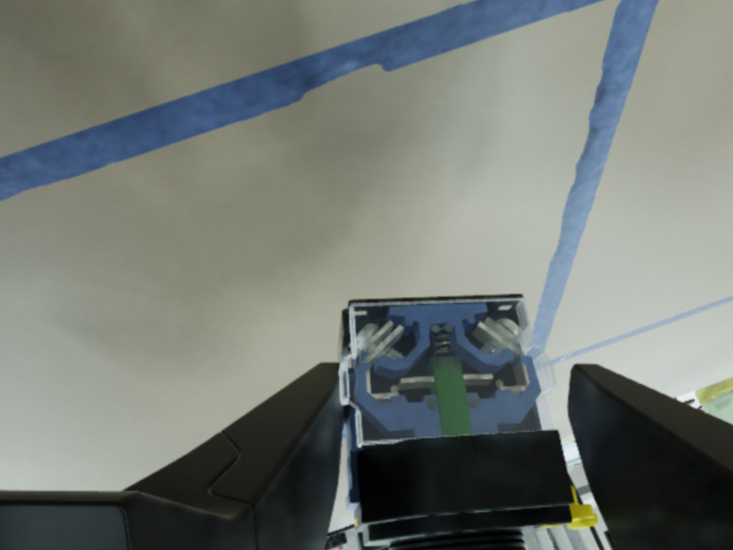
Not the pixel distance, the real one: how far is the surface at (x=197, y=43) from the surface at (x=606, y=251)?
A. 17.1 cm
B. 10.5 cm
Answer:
A.
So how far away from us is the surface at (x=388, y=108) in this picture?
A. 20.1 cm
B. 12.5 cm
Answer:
B.
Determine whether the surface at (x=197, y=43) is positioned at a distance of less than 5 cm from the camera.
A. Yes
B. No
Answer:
B.
